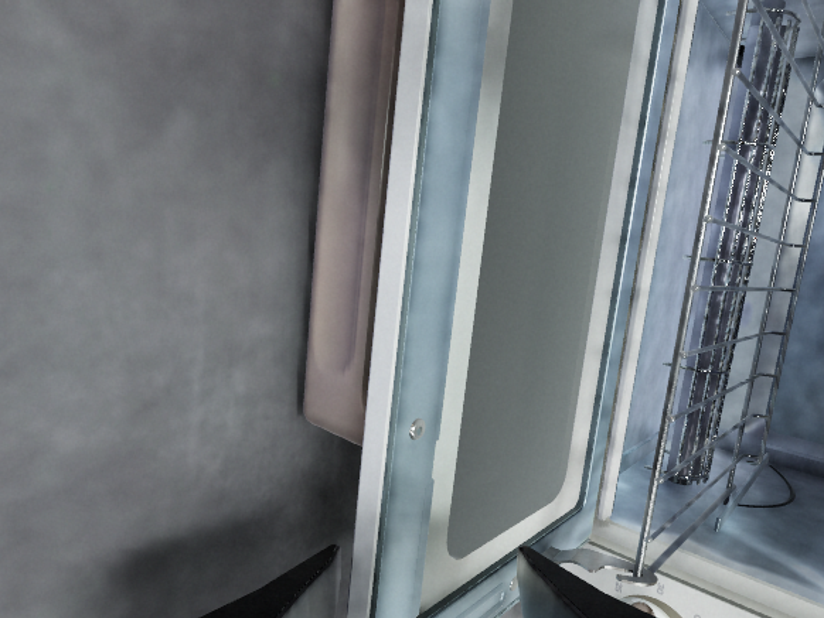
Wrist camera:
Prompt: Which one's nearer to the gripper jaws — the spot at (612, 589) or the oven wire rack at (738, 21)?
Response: The spot at (612, 589)

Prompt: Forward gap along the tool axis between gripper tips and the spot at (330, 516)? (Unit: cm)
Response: Approx. 3.0 cm

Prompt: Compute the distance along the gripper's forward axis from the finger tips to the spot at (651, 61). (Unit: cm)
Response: Approx. 11.2 cm

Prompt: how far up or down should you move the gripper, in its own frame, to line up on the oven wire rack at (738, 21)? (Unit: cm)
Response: 15.0 cm up

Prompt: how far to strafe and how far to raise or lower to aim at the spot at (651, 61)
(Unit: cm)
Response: 9.1 cm right; 14.8 cm up

